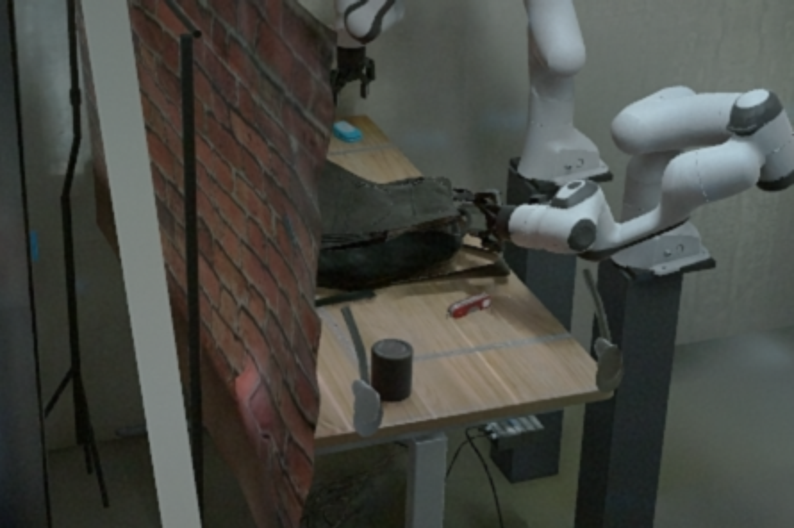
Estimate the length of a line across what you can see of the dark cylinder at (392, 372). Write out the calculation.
True span ≈ 12.6 cm
Endpoints: (392, 338), (392, 402)
Span in the image = 402 - 338 = 64 px
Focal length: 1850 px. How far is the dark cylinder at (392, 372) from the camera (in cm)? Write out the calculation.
Distance = focal length * true span / span in the image = 1850 * 12.6 / 64 = 364.2 cm
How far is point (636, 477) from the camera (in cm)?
441.6
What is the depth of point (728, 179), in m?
3.688
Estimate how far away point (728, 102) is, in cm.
385.4
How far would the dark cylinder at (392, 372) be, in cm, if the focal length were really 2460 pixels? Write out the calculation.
Distance = focal length * true span / span in the image = 2460 * 12.6 / 64 = 484.3 cm
